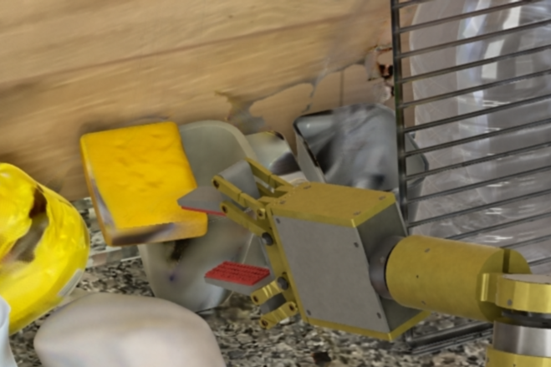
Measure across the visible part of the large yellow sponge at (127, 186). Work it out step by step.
True size ≈ 7.9 cm
Endpoints: (89, 193), (193, 176)
Size in pixels = sqrt((193 - 89)^2 + (193 - 176)^2) = 105 px
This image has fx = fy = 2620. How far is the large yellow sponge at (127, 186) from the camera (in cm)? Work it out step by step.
Depth = focal length * true size / size in pixels = 2620 * 7.9 / 105 = 197.1 cm
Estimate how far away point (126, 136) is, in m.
1.988
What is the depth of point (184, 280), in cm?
200.1
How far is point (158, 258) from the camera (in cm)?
198.2
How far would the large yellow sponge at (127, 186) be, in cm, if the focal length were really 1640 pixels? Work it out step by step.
Depth = focal length * true size / size in pixels = 1640 * 7.9 / 105 = 123.4 cm
